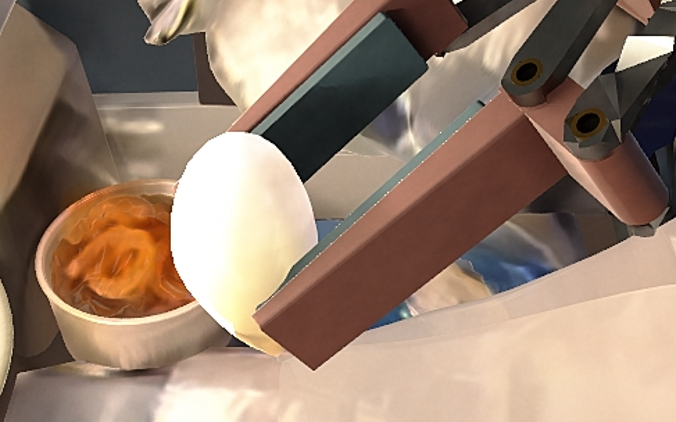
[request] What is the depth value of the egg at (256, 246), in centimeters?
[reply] 23.1 centimetres.
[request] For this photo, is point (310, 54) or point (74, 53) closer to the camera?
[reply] Point (310, 54).
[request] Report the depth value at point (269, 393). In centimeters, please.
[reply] 51.0 centimetres.
